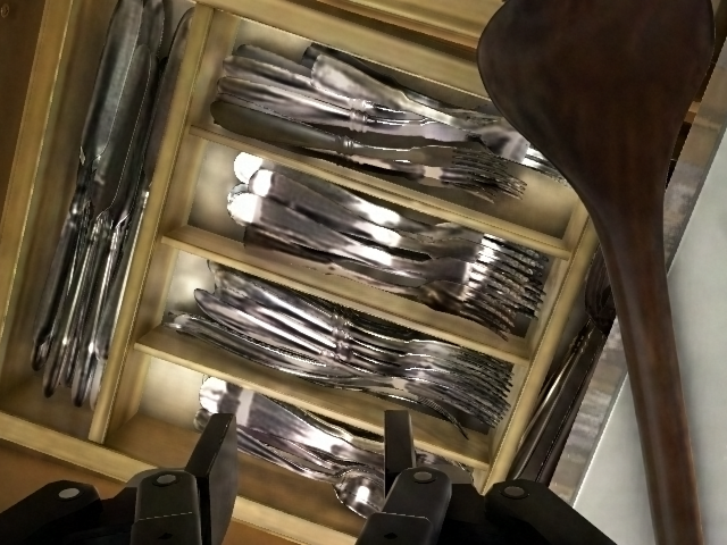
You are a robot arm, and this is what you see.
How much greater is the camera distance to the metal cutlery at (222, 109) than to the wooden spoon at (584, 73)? My estimate is 19.4 centimetres.
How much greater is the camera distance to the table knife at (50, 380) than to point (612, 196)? My estimate is 23.7 centimetres.
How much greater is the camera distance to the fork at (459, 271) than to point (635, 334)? My estimate is 18.9 centimetres.
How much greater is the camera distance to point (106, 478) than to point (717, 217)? My estimate is 27.8 centimetres.
